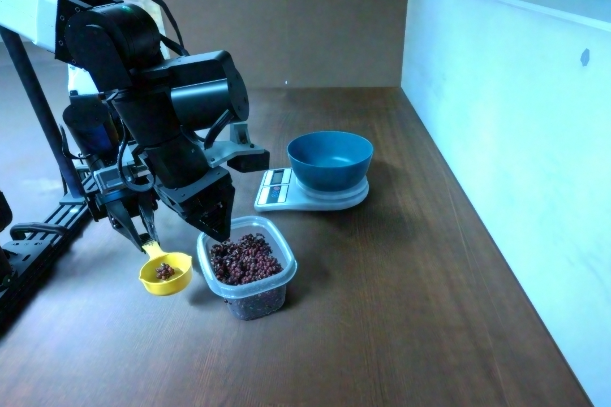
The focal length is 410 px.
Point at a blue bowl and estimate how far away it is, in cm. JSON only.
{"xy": [313, 163], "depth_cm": 87.5}
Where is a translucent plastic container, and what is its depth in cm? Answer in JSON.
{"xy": [240, 297], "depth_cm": 51.2}
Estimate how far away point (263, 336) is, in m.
0.54
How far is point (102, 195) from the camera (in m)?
0.59
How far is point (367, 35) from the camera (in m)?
1.42
